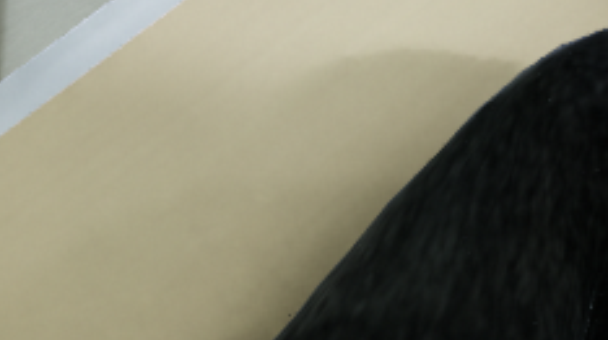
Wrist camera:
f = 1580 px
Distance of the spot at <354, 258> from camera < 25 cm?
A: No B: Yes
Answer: B
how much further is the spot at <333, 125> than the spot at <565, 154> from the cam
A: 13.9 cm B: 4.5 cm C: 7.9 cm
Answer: B
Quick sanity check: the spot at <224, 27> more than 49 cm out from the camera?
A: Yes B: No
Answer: B
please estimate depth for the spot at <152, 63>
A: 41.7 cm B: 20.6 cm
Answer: B
